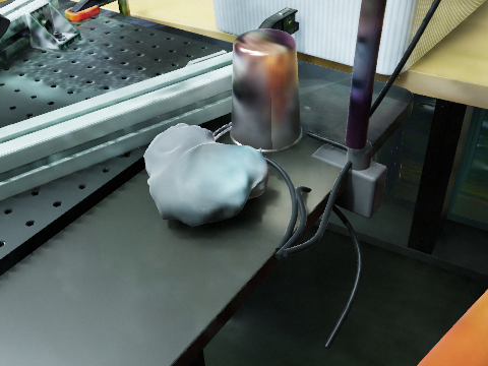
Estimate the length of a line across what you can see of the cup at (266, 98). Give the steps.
Physical span ≈ 10.5 cm
Edge pixels: (266, 28), (266, 153)
Apparent span = 153 - 28 = 125 px
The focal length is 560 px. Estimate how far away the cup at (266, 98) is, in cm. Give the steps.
Distance from the camera = focal length · physical span / apparent span = 560 · 10.5 / 125 = 47.0 cm
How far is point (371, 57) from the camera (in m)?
0.40
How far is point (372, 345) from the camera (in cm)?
123.5
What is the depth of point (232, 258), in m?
0.39
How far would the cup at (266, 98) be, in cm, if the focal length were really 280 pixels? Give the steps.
Distance from the camera = focal length · physical span / apparent span = 280 · 10.5 / 125 = 23.5 cm
